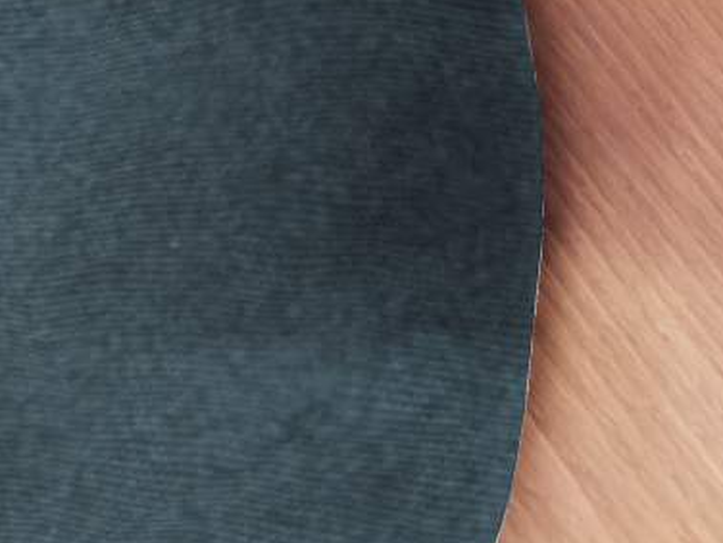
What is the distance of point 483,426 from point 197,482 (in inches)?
1.50

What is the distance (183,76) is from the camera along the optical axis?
0.148 meters

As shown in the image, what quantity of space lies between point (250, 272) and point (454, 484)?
38 mm

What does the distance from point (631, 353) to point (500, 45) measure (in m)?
0.046

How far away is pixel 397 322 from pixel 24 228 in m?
0.053

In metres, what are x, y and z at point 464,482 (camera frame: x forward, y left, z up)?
(0.137, -0.013, -0.027)

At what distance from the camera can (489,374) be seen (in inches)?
5.45

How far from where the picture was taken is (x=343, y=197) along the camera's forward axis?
0.143m

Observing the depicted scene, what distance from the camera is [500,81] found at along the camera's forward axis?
14.0cm

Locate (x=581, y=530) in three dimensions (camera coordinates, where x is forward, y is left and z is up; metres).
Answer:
(0.147, -0.030, -0.036)

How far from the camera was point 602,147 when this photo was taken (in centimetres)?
15.5

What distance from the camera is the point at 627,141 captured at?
15.5cm

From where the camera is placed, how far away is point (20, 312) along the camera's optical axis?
0.151 m

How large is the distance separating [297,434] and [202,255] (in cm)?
2.7

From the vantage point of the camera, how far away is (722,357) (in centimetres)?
14.7

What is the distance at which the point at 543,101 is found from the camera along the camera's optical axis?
15.8cm

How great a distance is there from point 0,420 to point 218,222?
0.129ft

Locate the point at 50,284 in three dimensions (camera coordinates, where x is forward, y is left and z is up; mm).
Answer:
(150, 42, -2)
